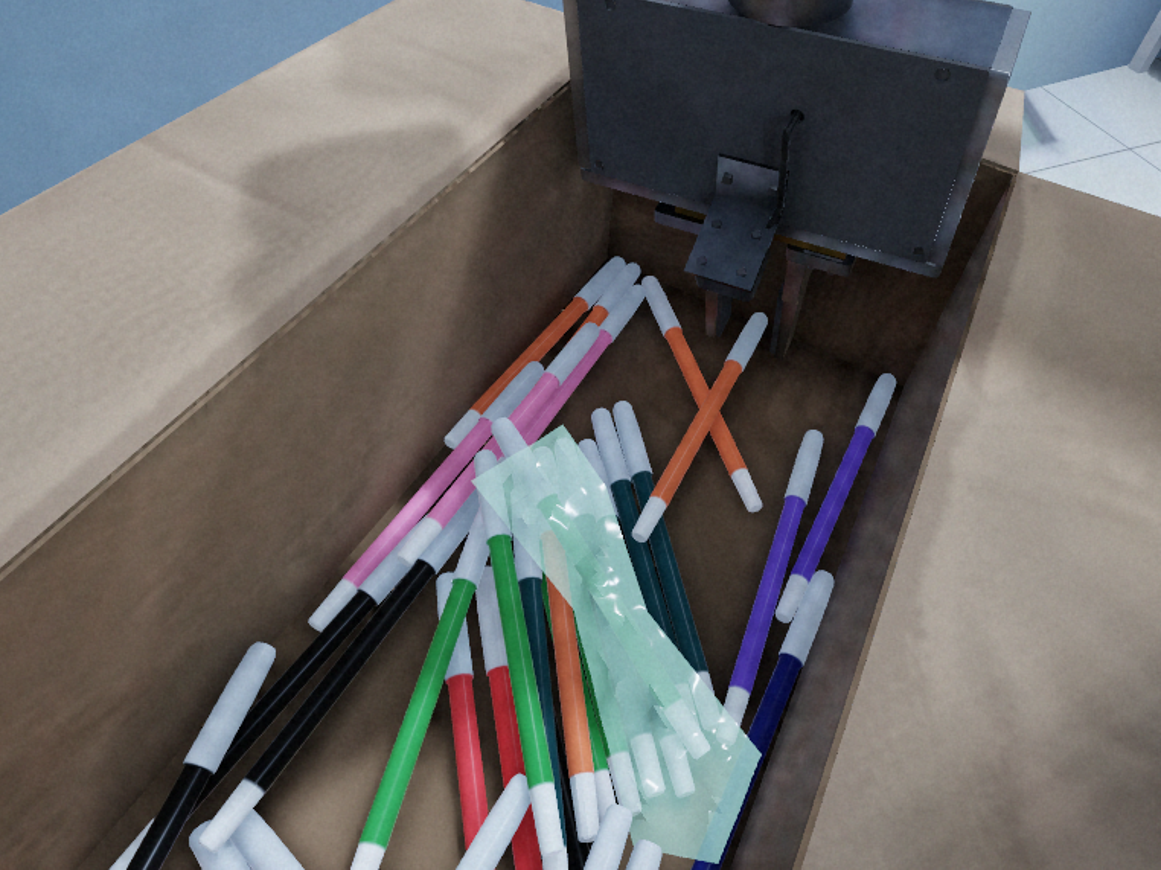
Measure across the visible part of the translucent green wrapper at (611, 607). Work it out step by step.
True span ≈ 15.3 cm
Opposite edges: (537, 441), (721, 854)
Apparent span = √((721 − 537)² + (854 − 441)²) = 452 px
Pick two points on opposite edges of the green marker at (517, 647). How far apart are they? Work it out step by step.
True span ≈ 11.6 cm
Opposite edges: (494, 510), (553, 855)
Apparent span = √((553 − 494)² + (855 − 510)²) = 350 px
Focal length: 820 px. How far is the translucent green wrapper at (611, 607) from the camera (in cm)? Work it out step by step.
Depth = focal length × true span ÷ apparent span = 820 × 15.3 ÷ 452 = 27.8 cm
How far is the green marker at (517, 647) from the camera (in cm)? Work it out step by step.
Depth = focal length × true span ÷ apparent span = 820 × 11.6 ÷ 350 = 27.2 cm
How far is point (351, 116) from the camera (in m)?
0.29
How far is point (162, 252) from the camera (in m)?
0.24
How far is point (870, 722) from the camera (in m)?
0.17
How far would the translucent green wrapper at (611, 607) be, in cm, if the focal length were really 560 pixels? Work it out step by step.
Depth = focal length × true span ÷ apparent span = 560 × 15.3 ÷ 452 = 19.0 cm
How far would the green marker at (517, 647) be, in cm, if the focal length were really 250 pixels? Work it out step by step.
Depth = focal length × true span ÷ apparent span = 250 × 11.6 ÷ 350 = 8.3 cm
